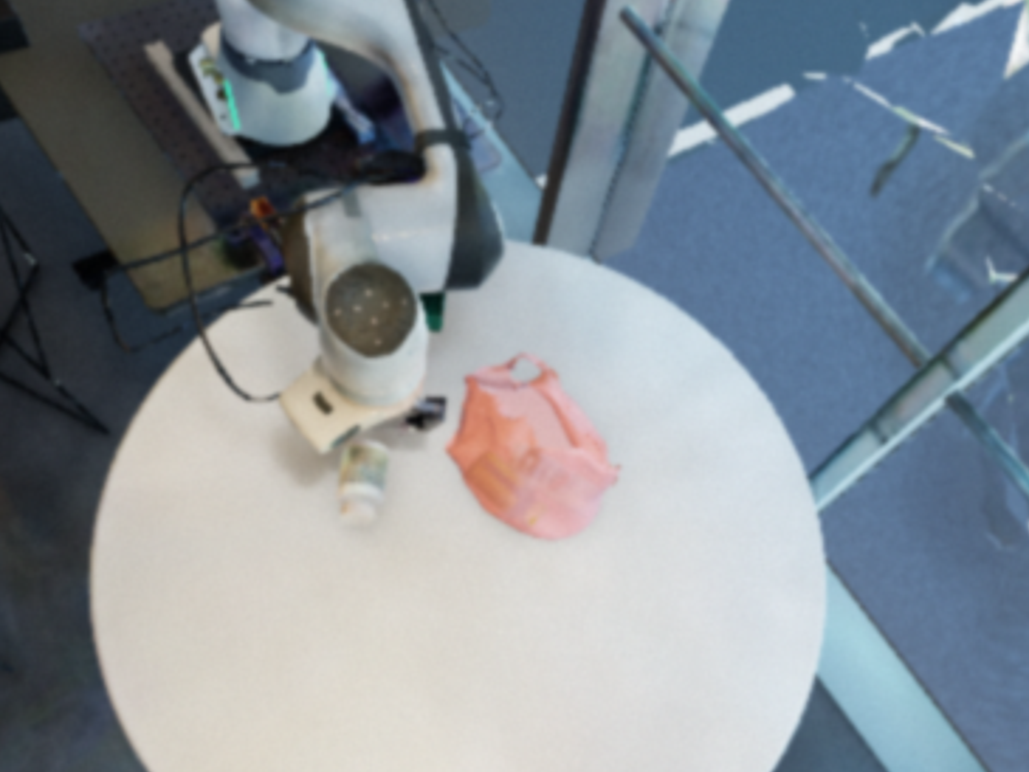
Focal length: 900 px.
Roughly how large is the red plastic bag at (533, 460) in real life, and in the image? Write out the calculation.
Actual size ≈ 25.6 cm
Opposite edges: (472, 375), (583, 529)
Apparent size = sqrt((583 - 472)^2 + (529 - 375)^2) = 190 px
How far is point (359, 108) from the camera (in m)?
1.389
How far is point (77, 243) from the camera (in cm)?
230.7
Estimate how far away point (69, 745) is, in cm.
183.6
